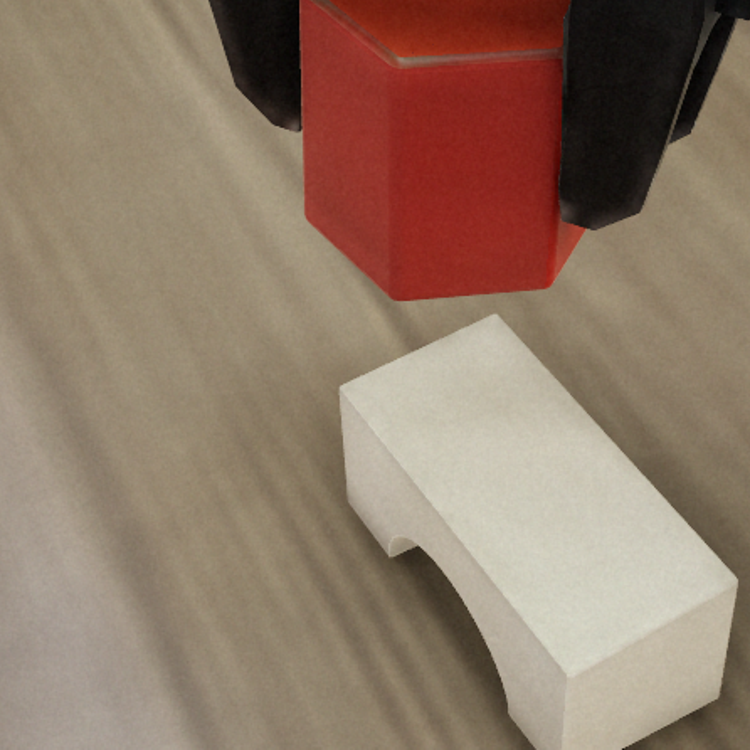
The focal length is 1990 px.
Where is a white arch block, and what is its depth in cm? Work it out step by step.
Location: (594, 554)
Edge pixels: (403, 356), (678, 719)
Span in pixels = sqrt((678 - 403)**2 + (719 - 356)**2) = 455 px
Real span ~ 6.7 cm
Depth = focal length * real span / span in pixels = 1990 * 6.7 / 455 = 29.3 cm
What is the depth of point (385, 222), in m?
0.26
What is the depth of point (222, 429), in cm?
33.1
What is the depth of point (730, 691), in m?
0.29
